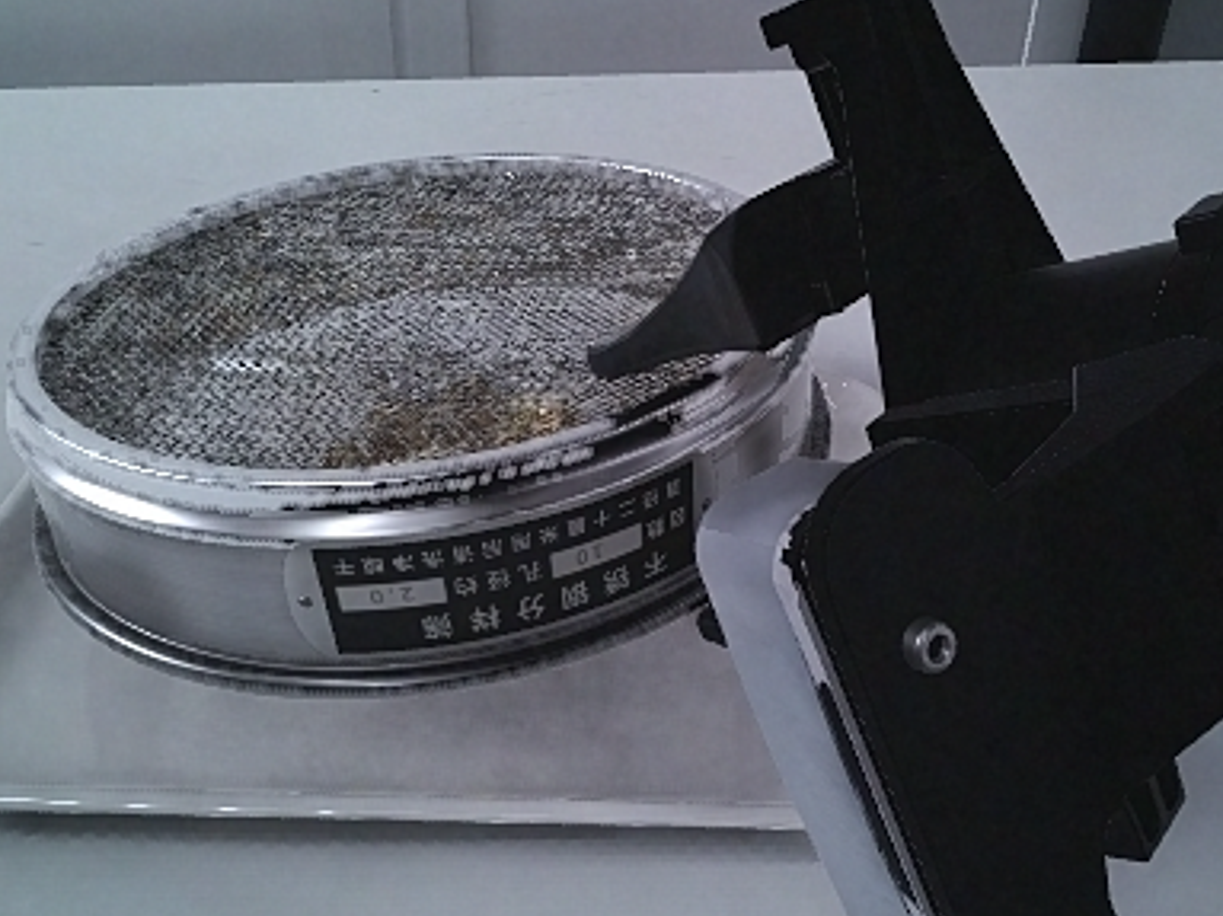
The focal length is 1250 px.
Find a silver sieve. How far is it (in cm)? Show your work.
Pixel: (617, 521)
Opposite edges: (35, 490), (810, 361)
Span in the image = √((810 − 35)² + (490 − 361)²) = 786 px
Actual span ≈ 16.7 cm
Depth = focal length × actual span ÷ span in the image = 1250 × 16.7 ÷ 786 = 26.6 cm
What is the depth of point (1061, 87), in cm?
73.9
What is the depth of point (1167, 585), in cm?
15.0
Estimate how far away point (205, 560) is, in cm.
24.4
